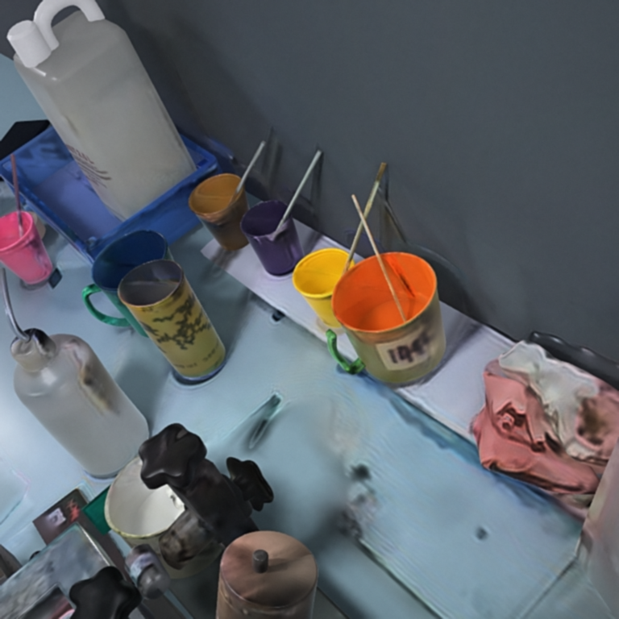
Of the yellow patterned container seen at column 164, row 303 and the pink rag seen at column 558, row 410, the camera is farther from the yellow patterned container.
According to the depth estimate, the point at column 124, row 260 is 97.9 centimetres from the camera.
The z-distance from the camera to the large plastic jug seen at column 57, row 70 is 89.4 centimetres.
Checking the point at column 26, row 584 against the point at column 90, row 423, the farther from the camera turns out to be the point at column 90, row 423.
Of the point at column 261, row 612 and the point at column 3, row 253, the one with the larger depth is the point at column 3, row 253.
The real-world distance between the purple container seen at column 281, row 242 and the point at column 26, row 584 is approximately 44.4 centimetres.
